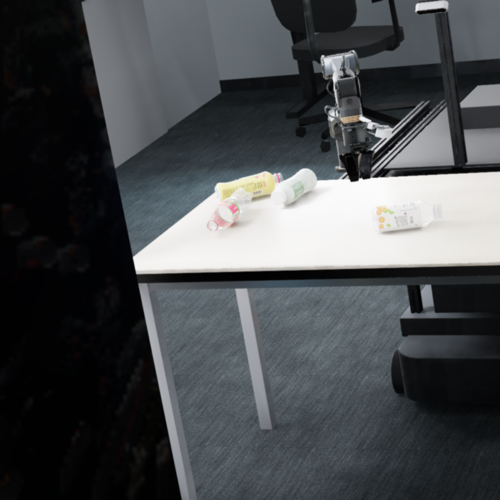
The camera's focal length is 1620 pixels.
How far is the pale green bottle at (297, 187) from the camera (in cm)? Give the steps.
True size ≈ 5.7 cm
Endpoints: (291, 176), (302, 194)
Size in the image = √((302 − 291)² + (194 − 176)²) = 21 px
Distance = focal length × true size / size in the image = 1620 × 5.7 / 21 = 439.7 cm
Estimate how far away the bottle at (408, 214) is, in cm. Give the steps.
True size ≈ 16.1 cm
Endpoints: (372, 219), (436, 211)
Size in the image = √((436 − 372)² + (219 − 211)²) = 64 px
Distance = focal length × true size / size in the image = 1620 × 16.1 / 64 = 407.5 cm
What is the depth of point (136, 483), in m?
4.033
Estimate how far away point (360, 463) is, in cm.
455.4
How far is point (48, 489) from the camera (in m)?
3.645
